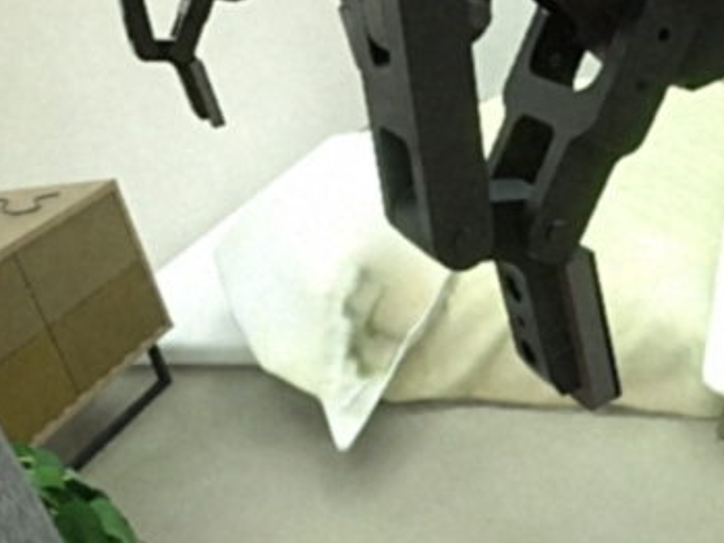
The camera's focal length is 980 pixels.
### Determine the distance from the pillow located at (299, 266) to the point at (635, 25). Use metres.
~1.78 meters

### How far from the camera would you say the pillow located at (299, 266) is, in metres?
~1.94 meters

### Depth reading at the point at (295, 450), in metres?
~1.85 meters

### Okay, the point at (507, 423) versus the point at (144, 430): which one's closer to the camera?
The point at (507, 423)

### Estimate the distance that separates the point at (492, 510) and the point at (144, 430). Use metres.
~0.87 meters

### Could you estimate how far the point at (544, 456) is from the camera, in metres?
~1.62 meters

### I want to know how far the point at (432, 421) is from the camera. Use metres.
~1.81 meters

